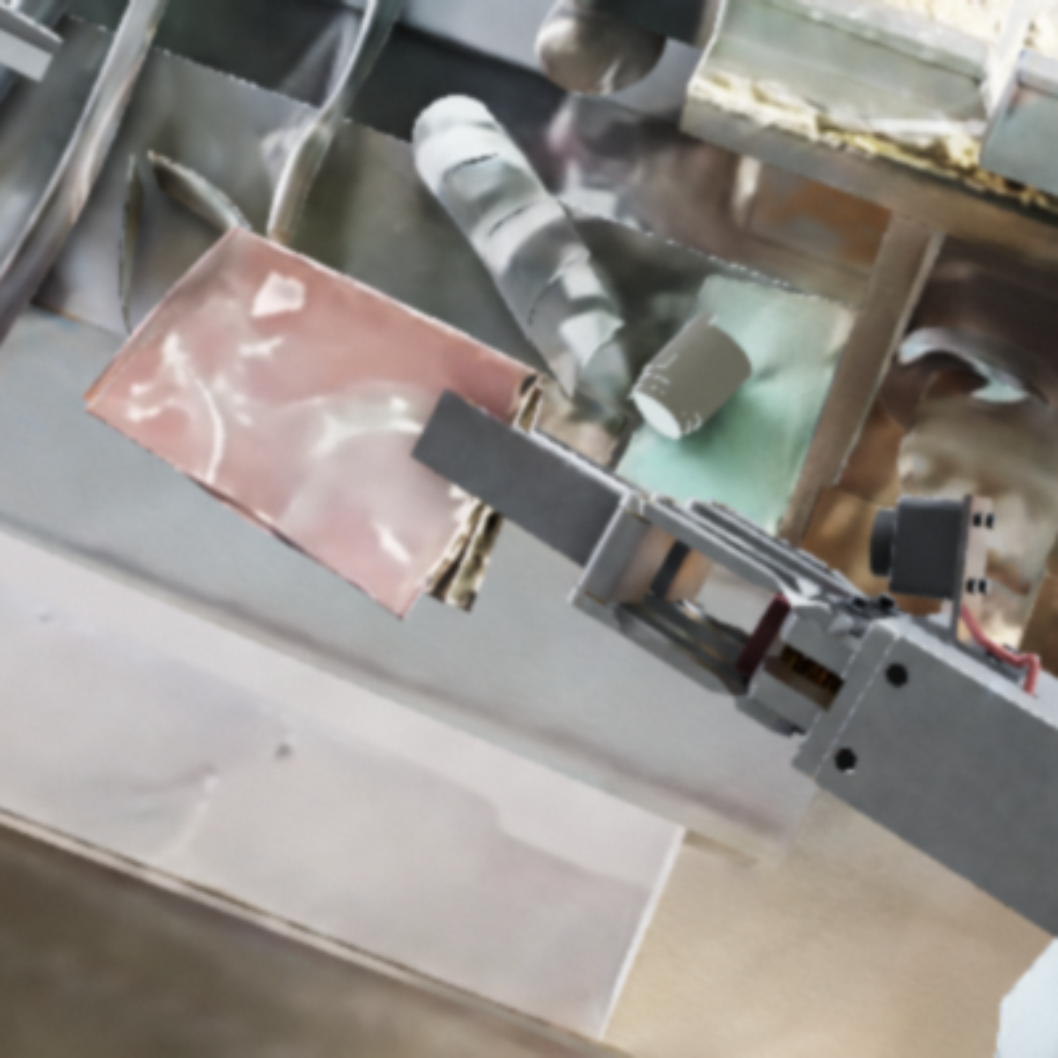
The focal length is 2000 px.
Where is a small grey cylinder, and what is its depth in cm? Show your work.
Position in the image: (707, 379)
Edges: (645, 420), (732, 338)
Size in the image = sqrt((732 - 645)^2 + (420 - 338)^2) = 120 px
Real size: about 5.0 cm
Depth = focal length * real size / size in the image = 2000 * 5.0 / 120 = 83.3 cm
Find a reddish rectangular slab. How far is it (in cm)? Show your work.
Position in the image: (300, 355)
Edges: (260, 528), (404, 304)
Size in the image = sqrt((404 - 260)^2 + (528 - 304)^2) = 266 px
Real size: about 7.6 cm
Depth = focal length * real size / size in the image = 2000 * 7.6 / 266 = 57.1 cm
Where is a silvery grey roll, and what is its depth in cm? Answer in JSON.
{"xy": [532, 260], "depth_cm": 85.9}
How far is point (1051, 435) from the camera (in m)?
0.694
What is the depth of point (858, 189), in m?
0.604
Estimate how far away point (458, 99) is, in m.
0.896
